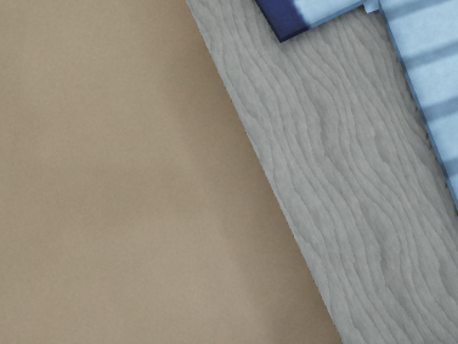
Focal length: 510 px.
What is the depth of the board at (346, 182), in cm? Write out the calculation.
True span ≈ 7.3 cm
Opposite edges: (283, 212), (431, 144)
Apparent span = √((431 − 283)² + (212 − 144)²) = 163 px
Depth = focal length × true span / apparent span = 510 × 7.3 / 163 = 22.8 cm
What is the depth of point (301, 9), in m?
0.243
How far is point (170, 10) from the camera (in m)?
0.359
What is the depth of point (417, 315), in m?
0.214
